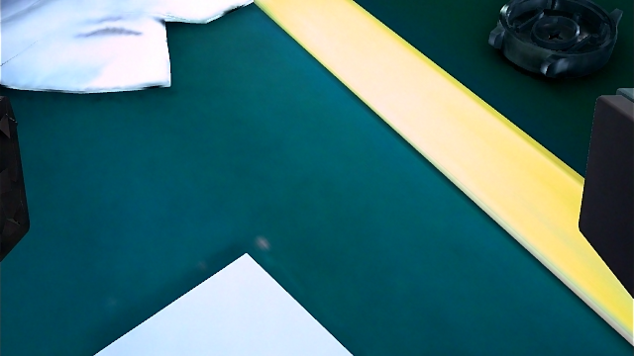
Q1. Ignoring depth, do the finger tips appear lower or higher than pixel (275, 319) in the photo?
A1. higher

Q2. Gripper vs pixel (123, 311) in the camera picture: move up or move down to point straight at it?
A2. down

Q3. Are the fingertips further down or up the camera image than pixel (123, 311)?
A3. up

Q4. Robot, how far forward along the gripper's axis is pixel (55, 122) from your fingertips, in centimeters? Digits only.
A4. 16.3

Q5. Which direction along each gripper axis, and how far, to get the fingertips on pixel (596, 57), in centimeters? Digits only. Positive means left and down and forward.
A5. [-11.2, 2.4, 19.3]

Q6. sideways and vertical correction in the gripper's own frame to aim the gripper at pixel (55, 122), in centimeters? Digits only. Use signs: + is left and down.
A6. [9.7, 4.3]

